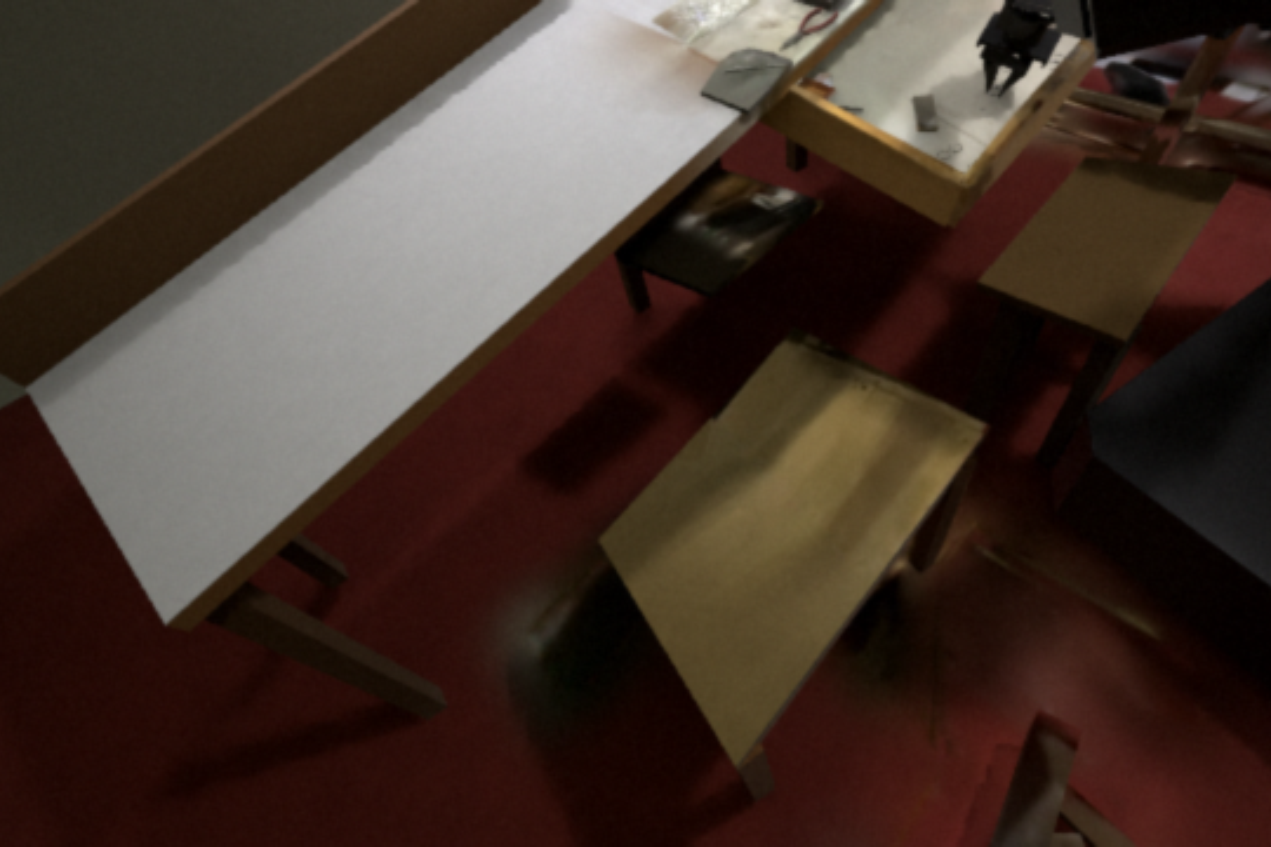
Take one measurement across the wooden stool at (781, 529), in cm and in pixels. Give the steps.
Physical size ≈ 54.6 cm
Edges: (680, 672), (891, 376)
Size in the image = √((891 - 680)² + (672 - 376)²) = 364 px
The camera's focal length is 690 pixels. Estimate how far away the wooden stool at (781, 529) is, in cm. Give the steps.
Distance from the camera = focal length × physical size / size in the image = 690 × 54.6 / 364 = 103.5 cm
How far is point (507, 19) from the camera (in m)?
1.205
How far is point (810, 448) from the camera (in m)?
1.023
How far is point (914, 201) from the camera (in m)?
1.025
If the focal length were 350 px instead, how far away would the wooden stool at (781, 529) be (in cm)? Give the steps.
Distance from the camera = focal length × physical size / size in the image = 350 × 54.6 / 364 = 52.5 cm
